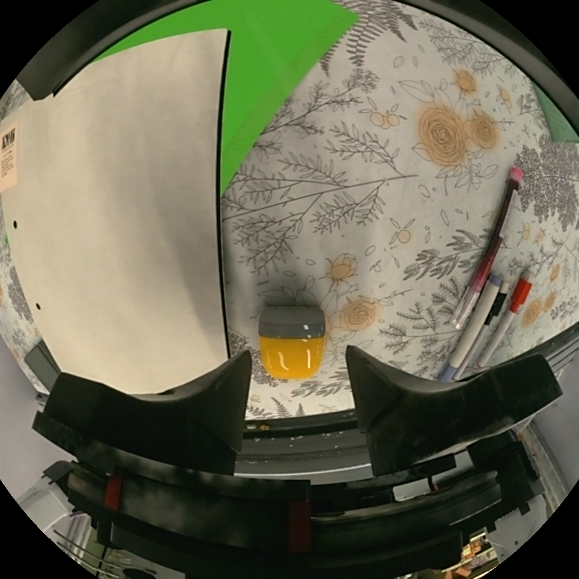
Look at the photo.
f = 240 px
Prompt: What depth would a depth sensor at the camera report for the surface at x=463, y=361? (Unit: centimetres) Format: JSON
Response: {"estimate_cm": 18.3}

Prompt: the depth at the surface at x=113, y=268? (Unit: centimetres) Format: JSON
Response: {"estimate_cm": 13.8}

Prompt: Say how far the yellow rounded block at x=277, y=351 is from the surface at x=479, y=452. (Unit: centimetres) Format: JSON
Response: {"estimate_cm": 27.7}

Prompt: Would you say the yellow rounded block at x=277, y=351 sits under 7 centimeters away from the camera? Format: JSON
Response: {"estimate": false}

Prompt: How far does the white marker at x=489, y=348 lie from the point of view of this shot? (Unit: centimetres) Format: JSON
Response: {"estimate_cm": 17.8}

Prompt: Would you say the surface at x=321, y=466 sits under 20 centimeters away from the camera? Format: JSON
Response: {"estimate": false}

